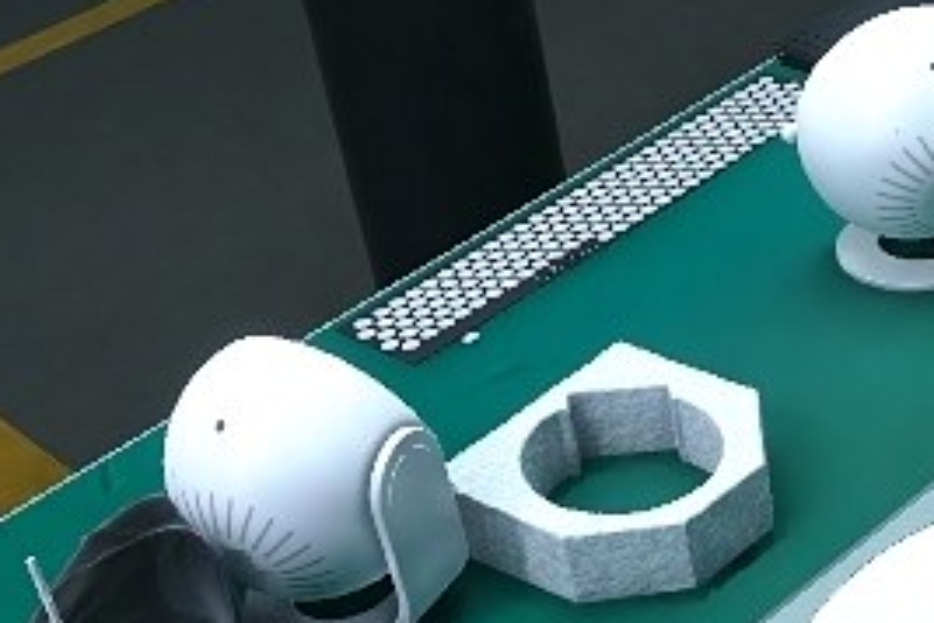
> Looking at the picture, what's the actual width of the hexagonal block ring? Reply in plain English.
Somewhere near 13.4 cm.
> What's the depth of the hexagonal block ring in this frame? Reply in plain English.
It's roughly 88.4 cm from the lens.
